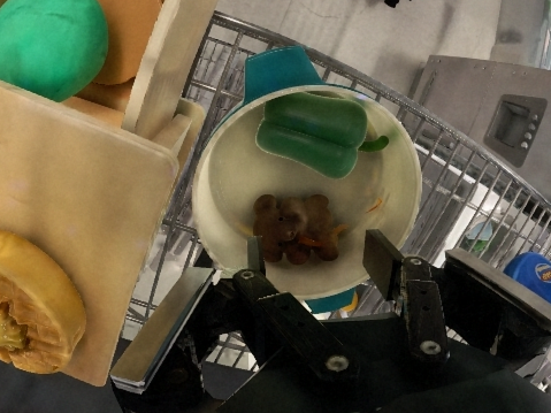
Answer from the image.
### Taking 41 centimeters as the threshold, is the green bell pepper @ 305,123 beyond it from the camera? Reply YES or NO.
NO

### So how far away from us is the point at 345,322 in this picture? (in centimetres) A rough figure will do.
10 centimeters

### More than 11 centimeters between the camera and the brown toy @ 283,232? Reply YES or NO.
YES

